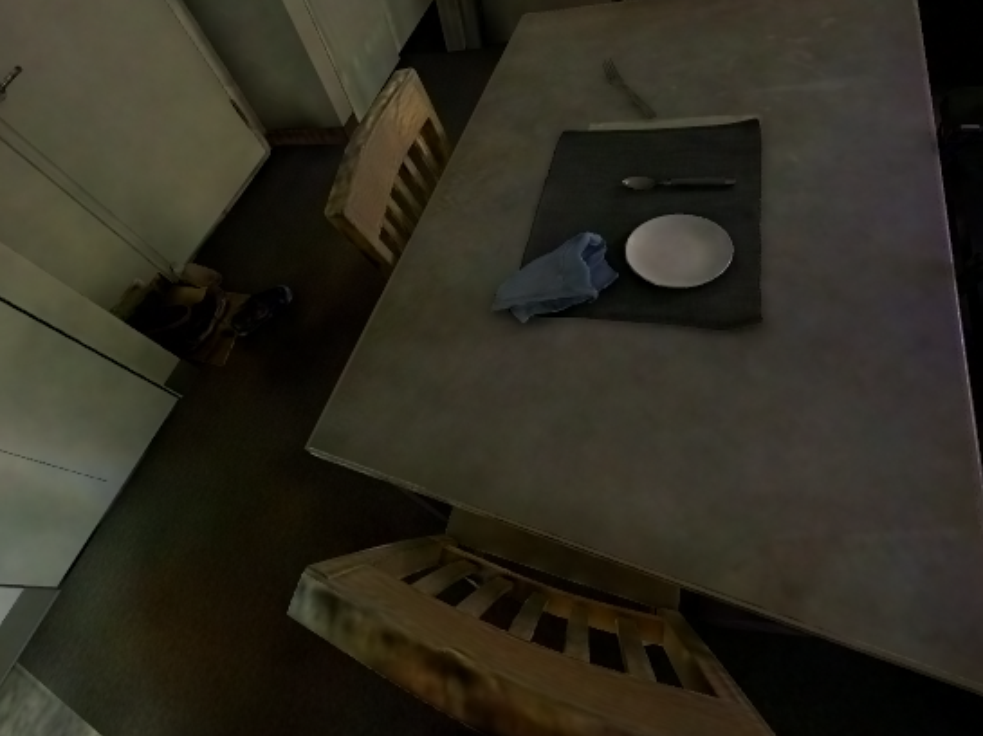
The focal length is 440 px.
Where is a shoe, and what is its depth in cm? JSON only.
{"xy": [257, 309], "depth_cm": 187.0}
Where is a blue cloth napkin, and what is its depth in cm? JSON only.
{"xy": [567, 275], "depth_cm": 64.9}
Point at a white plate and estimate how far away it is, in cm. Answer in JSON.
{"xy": [680, 246], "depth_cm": 65.8}
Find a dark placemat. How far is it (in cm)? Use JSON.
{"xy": [691, 152], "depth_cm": 74.6}
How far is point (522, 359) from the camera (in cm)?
64.3
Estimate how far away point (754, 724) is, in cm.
34.4
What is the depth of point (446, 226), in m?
0.825
